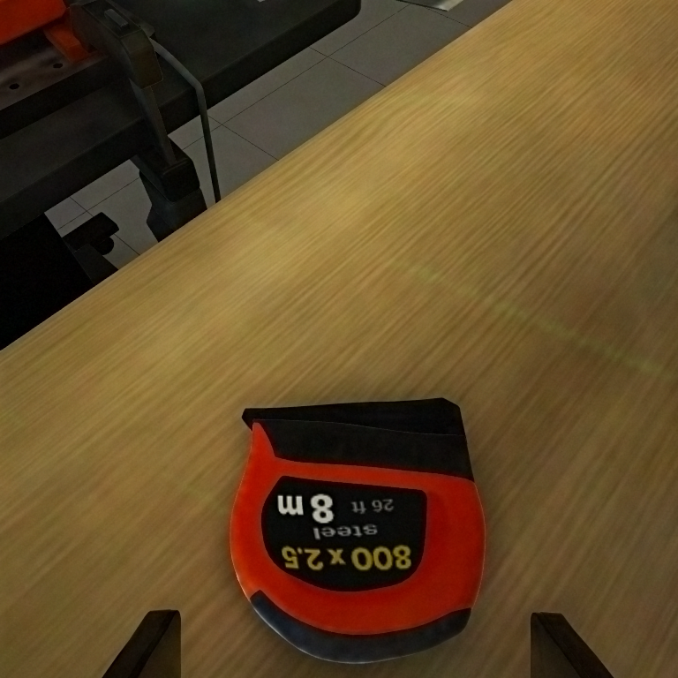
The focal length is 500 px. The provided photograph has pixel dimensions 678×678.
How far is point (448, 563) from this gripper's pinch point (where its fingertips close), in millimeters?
31

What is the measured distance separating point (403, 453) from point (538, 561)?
71 millimetres

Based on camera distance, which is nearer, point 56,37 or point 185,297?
point 185,297

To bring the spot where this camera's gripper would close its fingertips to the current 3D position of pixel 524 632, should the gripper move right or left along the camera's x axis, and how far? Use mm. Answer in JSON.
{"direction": "right", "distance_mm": 60}

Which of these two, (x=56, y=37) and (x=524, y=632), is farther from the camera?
(x=56, y=37)

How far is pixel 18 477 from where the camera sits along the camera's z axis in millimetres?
198

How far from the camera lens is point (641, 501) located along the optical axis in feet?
0.63

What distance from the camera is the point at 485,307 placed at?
0.24 m

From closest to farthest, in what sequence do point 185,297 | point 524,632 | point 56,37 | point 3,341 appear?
point 524,632
point 185,297
point 56,37
point 3,341

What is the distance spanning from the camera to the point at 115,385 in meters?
0.22

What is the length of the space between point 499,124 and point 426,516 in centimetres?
25.2

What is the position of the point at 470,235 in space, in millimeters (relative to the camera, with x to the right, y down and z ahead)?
(69, -54, 262)

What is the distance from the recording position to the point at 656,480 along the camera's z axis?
0.648 ft

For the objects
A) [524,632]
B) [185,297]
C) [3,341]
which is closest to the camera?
[524,632]

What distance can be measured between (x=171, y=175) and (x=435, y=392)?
18.7 centimetres

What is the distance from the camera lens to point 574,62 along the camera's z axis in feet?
1.12

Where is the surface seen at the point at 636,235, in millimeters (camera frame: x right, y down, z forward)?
(156, -54, 262)

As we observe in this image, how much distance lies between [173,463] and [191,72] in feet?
0.73

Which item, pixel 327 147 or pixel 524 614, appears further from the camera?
pixel 327 147

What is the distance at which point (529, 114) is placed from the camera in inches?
12.29

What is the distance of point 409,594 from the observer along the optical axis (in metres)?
0.14

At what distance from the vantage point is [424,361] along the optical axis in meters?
0.22

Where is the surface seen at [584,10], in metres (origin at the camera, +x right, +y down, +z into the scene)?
(0.184, -0.246, 0.374)

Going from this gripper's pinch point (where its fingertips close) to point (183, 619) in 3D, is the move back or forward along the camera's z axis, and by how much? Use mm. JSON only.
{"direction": "forward", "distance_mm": 39}

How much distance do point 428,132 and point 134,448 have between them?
0.788 ft

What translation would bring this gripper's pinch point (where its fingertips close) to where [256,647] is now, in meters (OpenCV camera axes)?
(-0.032, 0.029, 0.035)

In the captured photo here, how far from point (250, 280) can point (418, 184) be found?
11.1 cm
